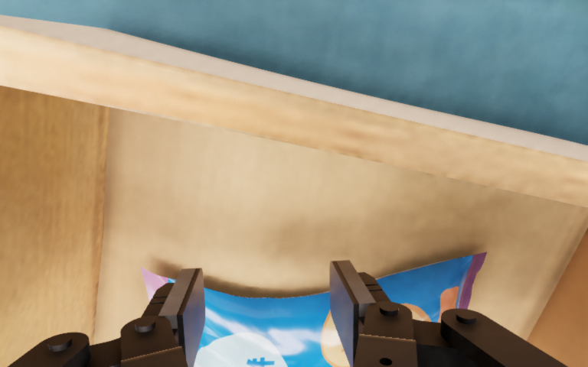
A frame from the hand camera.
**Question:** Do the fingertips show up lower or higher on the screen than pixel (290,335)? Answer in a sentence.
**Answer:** The fingertips are higher in the picture.

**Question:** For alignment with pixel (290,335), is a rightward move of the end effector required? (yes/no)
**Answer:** yes

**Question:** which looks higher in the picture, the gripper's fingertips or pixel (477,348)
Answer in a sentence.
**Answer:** In the picture, the gripper's fingertips appear higher than pixel (477,348).

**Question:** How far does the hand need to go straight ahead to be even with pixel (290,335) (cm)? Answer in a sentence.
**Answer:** In the pointing direction, the distance still to close between the jaws and pixel (290,335) is 4.8 cm.

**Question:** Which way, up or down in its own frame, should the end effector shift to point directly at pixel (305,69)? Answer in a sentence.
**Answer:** In gripper coordinates, pointing straight at pixel (305,69) requires the gripper to move up.

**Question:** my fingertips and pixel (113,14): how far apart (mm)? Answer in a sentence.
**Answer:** The distance from the fingertips to pixel (113,14) is 127 mm.

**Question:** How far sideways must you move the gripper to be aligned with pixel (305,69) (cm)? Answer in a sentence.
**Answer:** Taken left-right from the claw, pixel (305,69) is located 1.8 cm right.

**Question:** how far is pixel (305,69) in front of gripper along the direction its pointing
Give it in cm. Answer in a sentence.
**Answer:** The fingertips would draw even with pixel (305,69) after a forward move of 4.8 cm.

